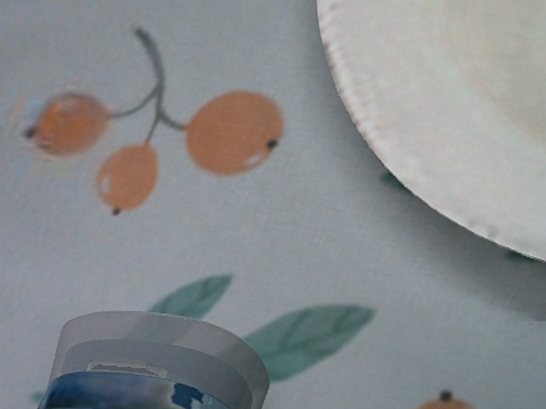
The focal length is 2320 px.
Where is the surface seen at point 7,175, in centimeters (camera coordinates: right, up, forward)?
(-7.4, 0.8, 64.7)

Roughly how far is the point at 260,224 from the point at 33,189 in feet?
0.22

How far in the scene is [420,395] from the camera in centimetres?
57.6

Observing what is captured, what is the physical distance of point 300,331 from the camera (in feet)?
1.95

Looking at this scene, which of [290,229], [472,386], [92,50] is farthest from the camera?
[92,50]

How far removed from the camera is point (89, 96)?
658 millimetres

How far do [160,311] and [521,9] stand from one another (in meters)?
0.13

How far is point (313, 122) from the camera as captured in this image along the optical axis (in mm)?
634

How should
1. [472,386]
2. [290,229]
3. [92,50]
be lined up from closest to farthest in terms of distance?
[472,386] < [290,229] < [92,50]

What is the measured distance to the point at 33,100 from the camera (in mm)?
662

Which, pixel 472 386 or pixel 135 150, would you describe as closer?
pixel 472 386

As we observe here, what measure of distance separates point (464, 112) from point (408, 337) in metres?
0.06

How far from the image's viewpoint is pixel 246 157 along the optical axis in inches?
24.89

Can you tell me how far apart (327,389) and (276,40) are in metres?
0.12

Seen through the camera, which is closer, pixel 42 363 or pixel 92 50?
pixel 42 363

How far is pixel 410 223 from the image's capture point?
60.7cm

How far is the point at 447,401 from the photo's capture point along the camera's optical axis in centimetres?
57.3

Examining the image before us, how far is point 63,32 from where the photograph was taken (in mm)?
674

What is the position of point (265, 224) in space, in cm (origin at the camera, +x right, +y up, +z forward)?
(-0.2, -0.5, 61.7)

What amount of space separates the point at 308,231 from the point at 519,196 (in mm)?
64

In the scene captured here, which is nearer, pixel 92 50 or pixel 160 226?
pixel 160 226

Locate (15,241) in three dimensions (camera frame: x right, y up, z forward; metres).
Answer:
(-0.070, -0.010, 0.633)

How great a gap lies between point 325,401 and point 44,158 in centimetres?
12.0
